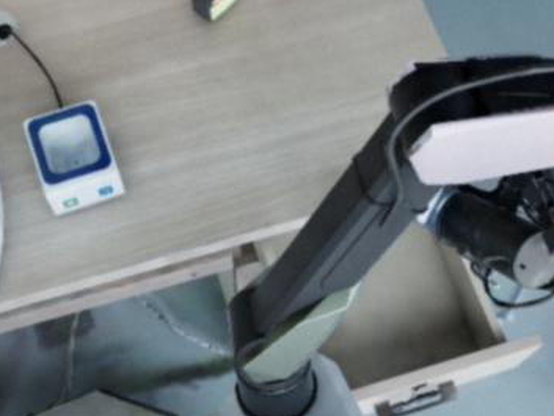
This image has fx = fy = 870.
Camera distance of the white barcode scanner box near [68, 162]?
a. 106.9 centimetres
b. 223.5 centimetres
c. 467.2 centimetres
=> a.
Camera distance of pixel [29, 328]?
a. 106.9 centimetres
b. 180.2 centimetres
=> b.
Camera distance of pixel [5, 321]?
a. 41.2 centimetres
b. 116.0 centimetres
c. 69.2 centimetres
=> b.
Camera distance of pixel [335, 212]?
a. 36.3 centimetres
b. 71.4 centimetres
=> b.
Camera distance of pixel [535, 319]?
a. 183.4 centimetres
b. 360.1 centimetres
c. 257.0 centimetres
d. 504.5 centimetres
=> a.
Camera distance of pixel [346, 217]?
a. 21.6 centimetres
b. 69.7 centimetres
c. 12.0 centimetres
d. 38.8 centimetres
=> b.
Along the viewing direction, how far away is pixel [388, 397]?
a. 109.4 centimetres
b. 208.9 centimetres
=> a.
